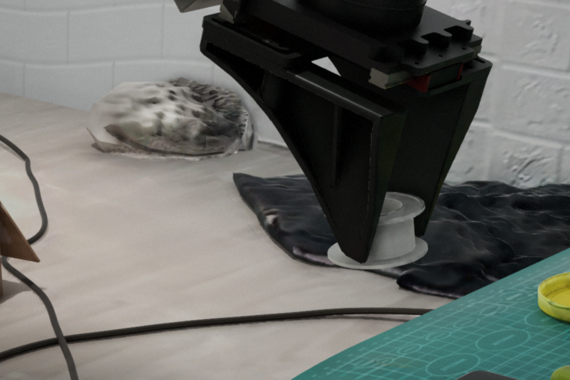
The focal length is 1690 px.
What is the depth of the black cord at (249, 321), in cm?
157.2
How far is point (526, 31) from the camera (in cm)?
189.1
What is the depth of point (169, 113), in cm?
213.9
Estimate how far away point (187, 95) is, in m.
2.20
